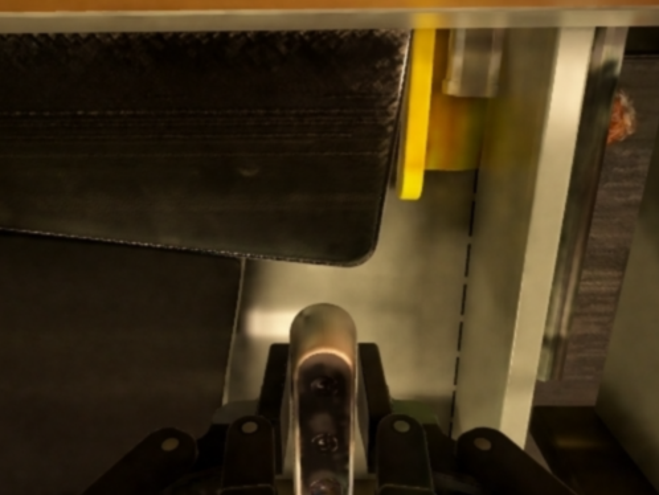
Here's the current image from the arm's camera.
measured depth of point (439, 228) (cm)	20.1
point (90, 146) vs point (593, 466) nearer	point (90, 146)
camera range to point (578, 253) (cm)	15.9
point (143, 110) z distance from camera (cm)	15.8
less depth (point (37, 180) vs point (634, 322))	point (37, 180)
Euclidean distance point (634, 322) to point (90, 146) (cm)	23.3
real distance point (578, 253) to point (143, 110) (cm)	15.5
